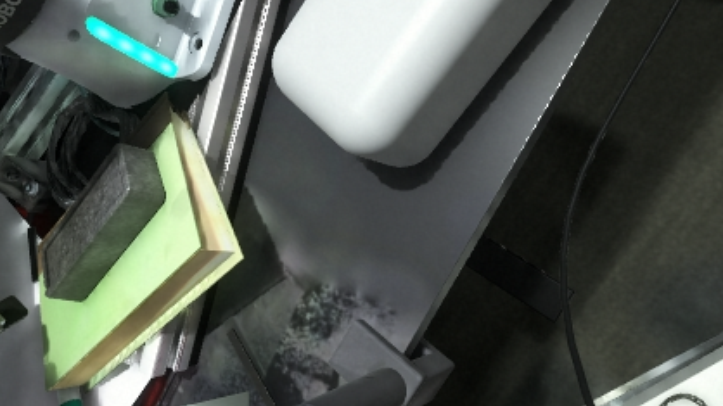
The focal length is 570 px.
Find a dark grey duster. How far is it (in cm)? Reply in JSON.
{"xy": [82, 232], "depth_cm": 40.4}
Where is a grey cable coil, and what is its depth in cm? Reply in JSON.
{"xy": [61, 196], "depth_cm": 55.3}
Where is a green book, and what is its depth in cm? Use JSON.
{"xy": [94, 334], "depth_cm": 41.8}
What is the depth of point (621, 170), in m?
1.113
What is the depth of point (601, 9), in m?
0.342
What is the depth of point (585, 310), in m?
1.122
